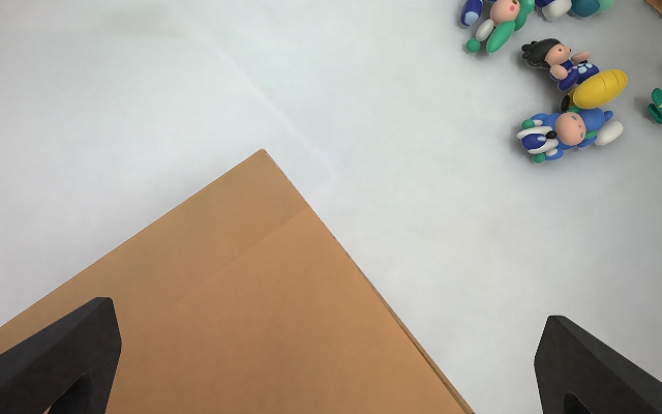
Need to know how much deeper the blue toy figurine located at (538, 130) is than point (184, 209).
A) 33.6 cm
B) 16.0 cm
B)
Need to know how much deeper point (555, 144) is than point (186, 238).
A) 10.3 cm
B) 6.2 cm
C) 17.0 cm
C)
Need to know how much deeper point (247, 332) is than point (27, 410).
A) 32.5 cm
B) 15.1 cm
B)
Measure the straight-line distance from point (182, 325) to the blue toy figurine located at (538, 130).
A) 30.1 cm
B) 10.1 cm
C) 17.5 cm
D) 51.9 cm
A)
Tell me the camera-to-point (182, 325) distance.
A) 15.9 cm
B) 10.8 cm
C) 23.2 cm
C)
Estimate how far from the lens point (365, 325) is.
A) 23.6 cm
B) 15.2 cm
A)
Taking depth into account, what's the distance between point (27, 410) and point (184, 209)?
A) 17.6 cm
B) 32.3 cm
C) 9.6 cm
A)
